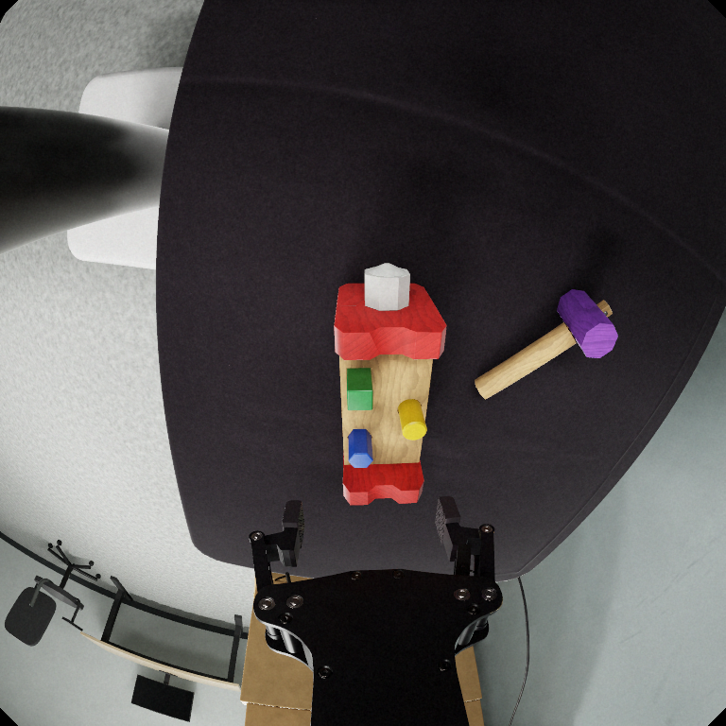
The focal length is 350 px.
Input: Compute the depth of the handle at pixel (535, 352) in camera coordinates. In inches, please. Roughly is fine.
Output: Around 10 in
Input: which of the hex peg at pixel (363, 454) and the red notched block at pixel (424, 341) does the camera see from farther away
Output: The hex peg
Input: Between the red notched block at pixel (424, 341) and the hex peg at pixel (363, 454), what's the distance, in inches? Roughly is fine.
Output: Around 3 in
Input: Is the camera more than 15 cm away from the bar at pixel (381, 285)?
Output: Yep
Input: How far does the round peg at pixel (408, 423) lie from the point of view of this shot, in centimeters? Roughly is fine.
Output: Around 21 cm
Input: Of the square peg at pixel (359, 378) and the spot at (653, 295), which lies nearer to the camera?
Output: The square peg at pixel (359, 378)
